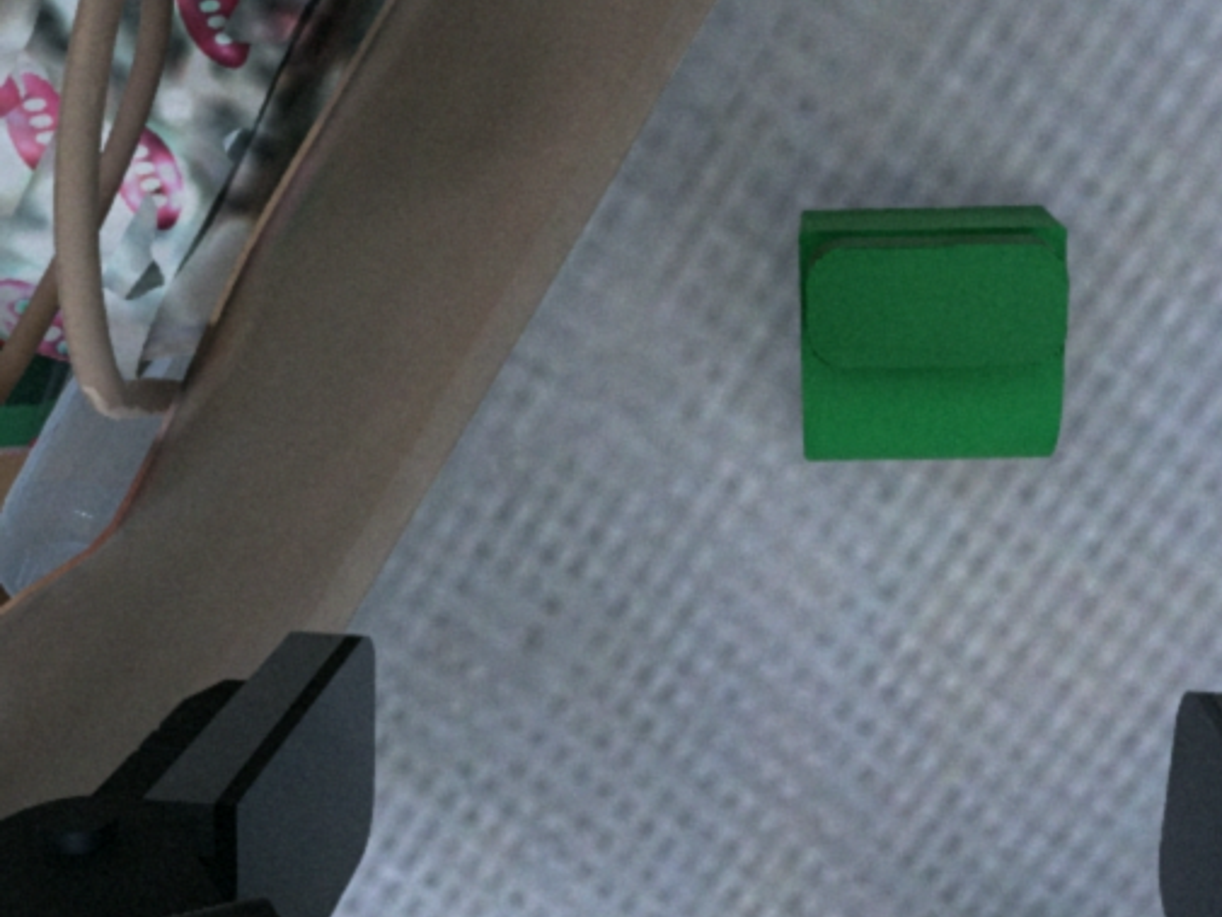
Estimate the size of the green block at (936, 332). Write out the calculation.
Physical span ≈ 6.0 cm
Edge pixels: (801, 335), (1066, 331)
Span in pixels = √((1066 - 801)² + (335 - 331)²) = 265 px
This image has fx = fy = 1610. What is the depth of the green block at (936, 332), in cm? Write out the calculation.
Depth = focal length · physical span / span in pixels = 1610 · 6.0 / 265 = 36.5 cm
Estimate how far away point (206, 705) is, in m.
0.138
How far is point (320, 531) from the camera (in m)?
0.271
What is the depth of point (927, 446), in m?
0.394
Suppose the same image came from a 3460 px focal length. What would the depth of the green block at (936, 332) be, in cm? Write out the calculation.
Depth = focal length · physical span / span in pixels = 3460 · 6.0 / 265 = 78.3 cm
